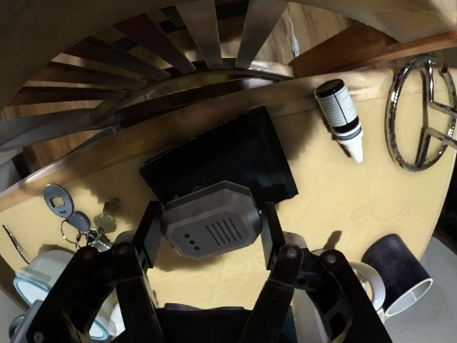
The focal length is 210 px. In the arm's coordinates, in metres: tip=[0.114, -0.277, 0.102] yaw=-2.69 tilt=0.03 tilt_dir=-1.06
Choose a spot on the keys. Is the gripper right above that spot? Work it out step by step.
Keys: at (101, 239)
Spot straight below the gripper: (213, 180)
Error right in the image ~ -0.138 m
Error up in the image ~ -0.088 m
Image right, in the arm's axes = (cos(yaw), sin(yaw)) = (cos(-2.69), sin(-2.69)) = (-0.900, -0.436)
Image up, in the arm's axes = (-sin(yaw), cos(yaw)) = (0.436, -0.900)
Move = error right * image right + error up * image up = -0.138 * (-0.900, -0.436) + (-0.088) * (0.436, -0.900) = (0.086, 0.139) m
New position = tip + move = (0.114, -0.277) + (0.086, 0.139) = (0.200, -0.138) m
Distance to move = sqrt(0.086**2 + 0.139**2) = 0.163 m
Lined up (within 0.02 m)? 0.163 >= 0.02, so no
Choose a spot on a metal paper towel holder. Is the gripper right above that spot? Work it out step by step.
Metal paper towel holder: at (391, 106)
Spot straight below the gripper: (213, 180)
Error right in the image ~ 0.163 m
Error up in the image ~ 0.072 m
Image right, in the arm's axes = (cos(yaw), sin(yaw)) = (cos(-2.69), sin(-2.69)) = (-0.900, -0.436)
Image up, in the arm's axes = (-sin(yaw), cos(yaw)) = (0.436, -0.900)
Move = error right * image right + error up * image up = 0.163 * (-0.900, -0.436) + 0.072 * (0.436, -0.900) = (-0.115, -0.136) m
New position = tip + move = (0.114, -0.277) + (-0.115, -0.136) = (-0.001, -0.413) m
Distance to move = sqrt((-0.115)**2 + (-0.136)**2) = 0.178 m
Lined up (within 0.02 m)? 0.178 >= 0.02, so no
